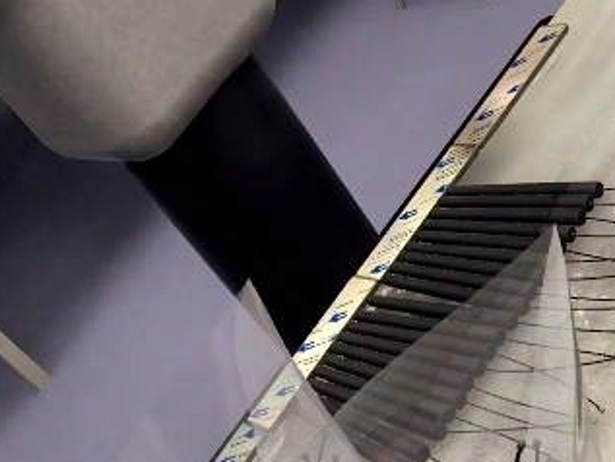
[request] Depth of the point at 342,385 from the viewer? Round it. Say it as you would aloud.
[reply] fifty-three centimetres
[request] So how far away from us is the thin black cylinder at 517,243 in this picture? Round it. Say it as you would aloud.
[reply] fifty-three centimetres
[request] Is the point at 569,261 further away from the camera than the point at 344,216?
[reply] no
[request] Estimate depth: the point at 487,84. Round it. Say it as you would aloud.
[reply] two hundred fourteen centimetres
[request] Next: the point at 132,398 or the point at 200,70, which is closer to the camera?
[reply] the point at 200,70
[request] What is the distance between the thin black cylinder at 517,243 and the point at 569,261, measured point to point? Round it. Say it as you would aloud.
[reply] three centimetres
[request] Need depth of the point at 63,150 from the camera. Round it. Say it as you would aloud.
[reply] sixty-eight centimetres
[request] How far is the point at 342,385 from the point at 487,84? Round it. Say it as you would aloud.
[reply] one hundred seventy centimetres
